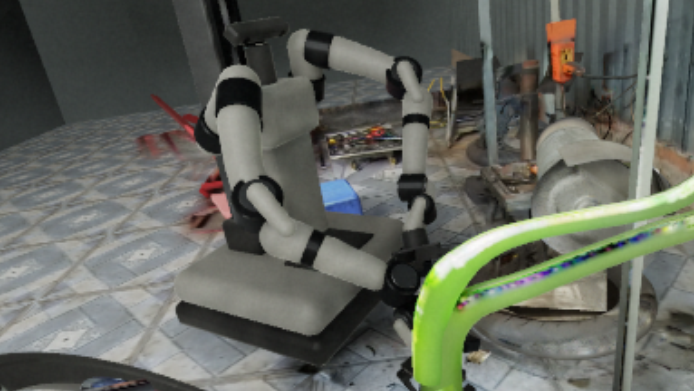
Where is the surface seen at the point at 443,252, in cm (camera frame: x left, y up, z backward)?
(-19.1, -11.4, -96.8)

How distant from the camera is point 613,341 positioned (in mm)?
967

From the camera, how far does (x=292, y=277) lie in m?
1.160

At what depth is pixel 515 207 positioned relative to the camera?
133.1 cm

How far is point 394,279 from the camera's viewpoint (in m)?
0.810

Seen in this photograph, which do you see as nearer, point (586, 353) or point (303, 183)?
point (586, 353)

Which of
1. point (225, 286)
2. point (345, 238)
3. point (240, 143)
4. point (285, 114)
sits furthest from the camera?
point (345, 238)

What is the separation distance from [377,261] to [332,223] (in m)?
0.586

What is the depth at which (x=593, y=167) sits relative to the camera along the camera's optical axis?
0.822m

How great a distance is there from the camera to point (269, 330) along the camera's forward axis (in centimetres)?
113.5

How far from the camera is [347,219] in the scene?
55.76 inches

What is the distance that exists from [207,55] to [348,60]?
0.330m

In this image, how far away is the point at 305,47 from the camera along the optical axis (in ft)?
3.895

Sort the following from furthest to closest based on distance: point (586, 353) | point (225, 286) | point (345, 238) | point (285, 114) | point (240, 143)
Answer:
point (345, 238), point (225, 286), point (285, 114), point (586, 353), point (240, 143)

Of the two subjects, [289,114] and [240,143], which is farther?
[289,114]

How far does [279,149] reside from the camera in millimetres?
1150

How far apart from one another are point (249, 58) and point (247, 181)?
0.394 meters

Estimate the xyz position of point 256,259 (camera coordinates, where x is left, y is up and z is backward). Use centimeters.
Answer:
(23.3, -16.6, -127.9)

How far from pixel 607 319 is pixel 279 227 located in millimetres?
707

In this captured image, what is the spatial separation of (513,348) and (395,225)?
0.452m

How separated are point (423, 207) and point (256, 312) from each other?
0.447 m

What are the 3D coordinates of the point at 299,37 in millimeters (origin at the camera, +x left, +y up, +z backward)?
(114, 385, -1191)

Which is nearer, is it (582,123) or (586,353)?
(586,353)
